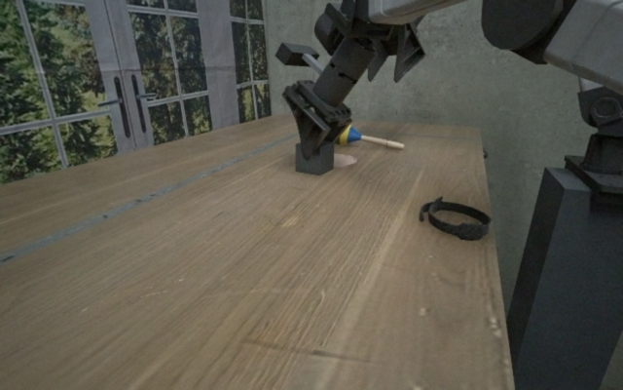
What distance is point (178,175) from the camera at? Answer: 61.8 centimeters.
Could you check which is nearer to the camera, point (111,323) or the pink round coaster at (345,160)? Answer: Point (111,323).
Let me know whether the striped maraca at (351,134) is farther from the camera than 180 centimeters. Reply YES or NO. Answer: NO.
